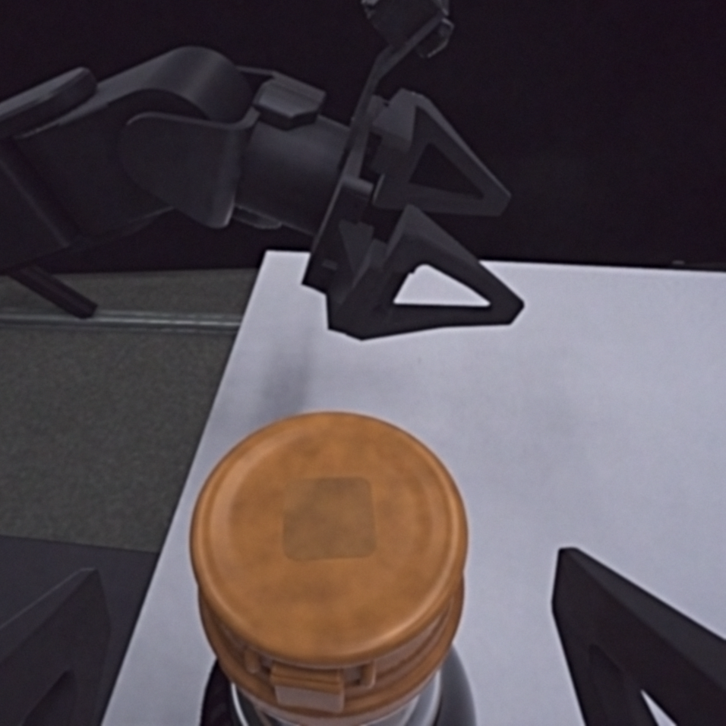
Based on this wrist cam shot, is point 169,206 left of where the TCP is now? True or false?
true
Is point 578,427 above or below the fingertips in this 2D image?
above
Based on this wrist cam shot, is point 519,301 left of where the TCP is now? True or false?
false
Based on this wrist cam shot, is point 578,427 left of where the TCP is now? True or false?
false
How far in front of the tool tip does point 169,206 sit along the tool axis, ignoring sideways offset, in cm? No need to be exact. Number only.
23
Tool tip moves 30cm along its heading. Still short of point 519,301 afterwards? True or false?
false
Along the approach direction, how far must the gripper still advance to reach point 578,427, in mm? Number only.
260
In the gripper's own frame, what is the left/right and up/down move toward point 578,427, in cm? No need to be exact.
right by 17 and down by 13
